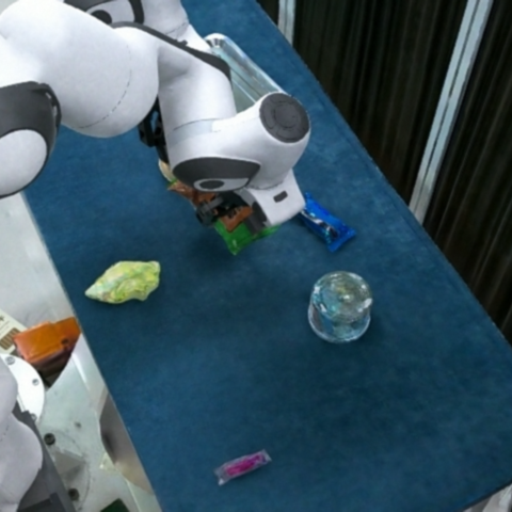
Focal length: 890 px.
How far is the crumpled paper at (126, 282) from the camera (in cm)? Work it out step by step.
Physical span ≈ 10.1 cm
Endpoints: (94, 282), (158, 282)
Apparent span = 158 - 94 = 64 px
Depth = focal length · physical span / apparent span = 890 · 10.1 / 64 = 140.5 cm
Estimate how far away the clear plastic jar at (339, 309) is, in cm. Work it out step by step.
Physical span ≈ 10.9 cm
Endpoints: (333, 338), (347, 272)
Apparent span = √((347 - 333)² + (338 - 272)²) = 67 px
Depth = focal length · physical span / apparent span = 890 · 10.9 / 67 = 144.8 cm
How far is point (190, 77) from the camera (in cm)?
110.8
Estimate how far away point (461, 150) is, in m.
1.61
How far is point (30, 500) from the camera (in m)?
1.23
